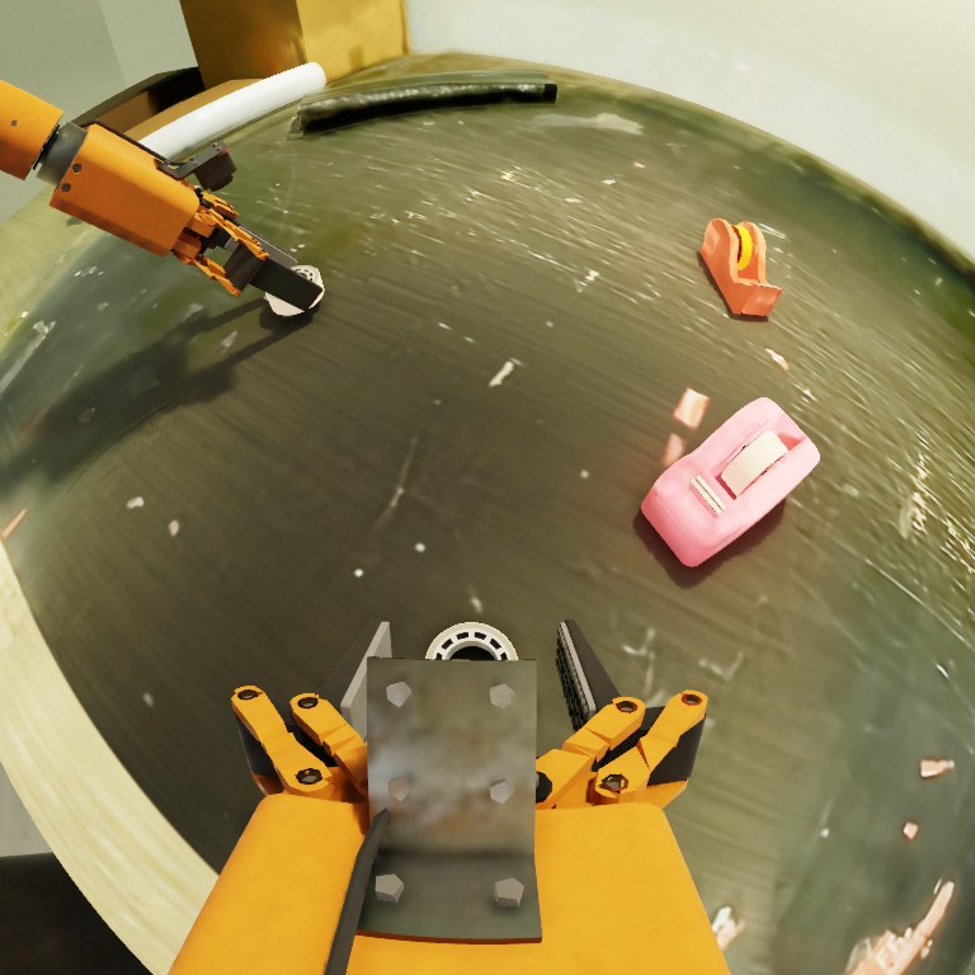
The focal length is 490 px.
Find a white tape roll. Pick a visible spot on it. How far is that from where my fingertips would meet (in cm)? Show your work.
Where the fingertips would meet: pixel (473, 635), depth ≈ 20.0 cm
White tape roll: pixel (446, 641), depth ≈ 21.5 cm
Ahead = object depth − fingertip depth = 21.5 − 20.0 = 1.5 cm
Right of the fingertips ≈ -1.3 cm
Down from the fingertips ≈ 0.8 cm
Distance = √(ahead² + right² + down²) = √(1.5² + (-1.3)² + 0.8²) = 2.1 cm
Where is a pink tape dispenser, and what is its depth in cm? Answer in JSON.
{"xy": [686, 504], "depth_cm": 22.9}
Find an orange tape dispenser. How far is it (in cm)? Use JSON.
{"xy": [734, 290], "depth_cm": 33.5}
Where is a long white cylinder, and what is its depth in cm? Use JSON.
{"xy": [216, 116], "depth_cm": 54.9}
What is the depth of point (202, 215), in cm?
21.4
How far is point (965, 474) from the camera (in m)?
0.274
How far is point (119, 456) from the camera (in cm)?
28.1
